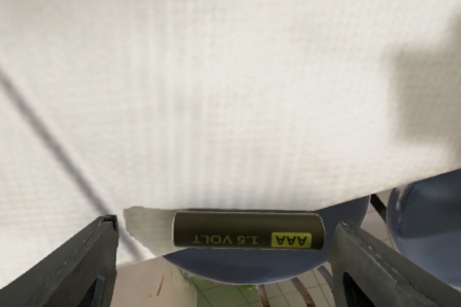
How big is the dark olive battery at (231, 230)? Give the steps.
Real span ≈ 4.3 cm
Opposite edges: (172, 229), (325, 232)
Span in the image = √((325 − 172)² + (232 − 229)²) = 153 px
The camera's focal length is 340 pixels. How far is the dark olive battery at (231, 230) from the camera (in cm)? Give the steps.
Distance from the camera = focal length × real span ÷ span in the image = 340 × 4.3 ÷ 153 = 9.6 cm
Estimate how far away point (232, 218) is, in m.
0.097
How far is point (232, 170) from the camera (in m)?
0.097
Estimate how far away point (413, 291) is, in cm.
6.0
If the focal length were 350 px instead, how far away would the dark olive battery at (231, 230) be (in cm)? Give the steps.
Distance from the camera = focal length × real span ÷ span in the image = 350 × 4.3 ÷ 153 = 9.8 cm
